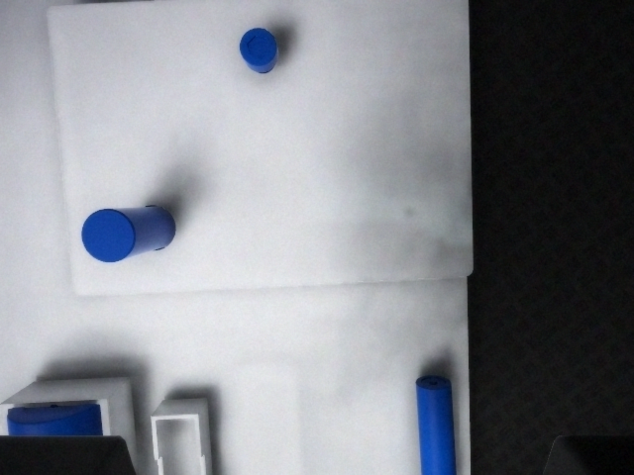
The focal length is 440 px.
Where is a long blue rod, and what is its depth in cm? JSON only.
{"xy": [434, 407], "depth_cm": 17.0}
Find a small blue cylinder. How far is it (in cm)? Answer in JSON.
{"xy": [255, 46], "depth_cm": 14.5}
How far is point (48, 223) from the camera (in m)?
0.177
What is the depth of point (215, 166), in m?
0.162
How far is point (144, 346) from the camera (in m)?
0.181
